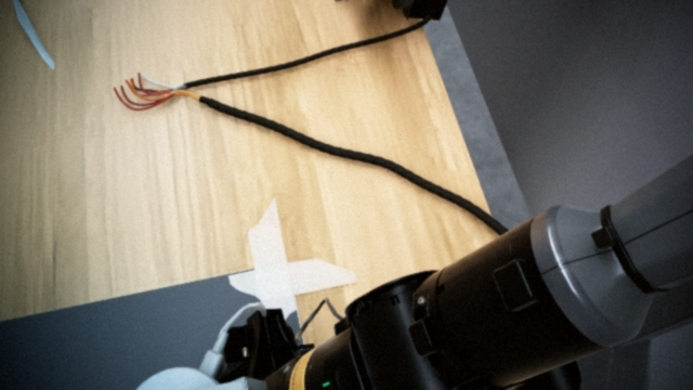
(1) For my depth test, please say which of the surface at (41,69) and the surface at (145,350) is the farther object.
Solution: The surface at (41,69) is the farther one.
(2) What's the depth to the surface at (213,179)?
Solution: The depth is 572 mm.
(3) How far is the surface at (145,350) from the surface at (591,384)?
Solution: It's about 349 mm.
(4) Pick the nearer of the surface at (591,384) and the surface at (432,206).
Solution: Closer: the surface at (591,384)
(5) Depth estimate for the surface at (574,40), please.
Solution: That's 1086 mm.
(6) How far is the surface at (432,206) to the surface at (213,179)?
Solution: Approximately 215 mm.
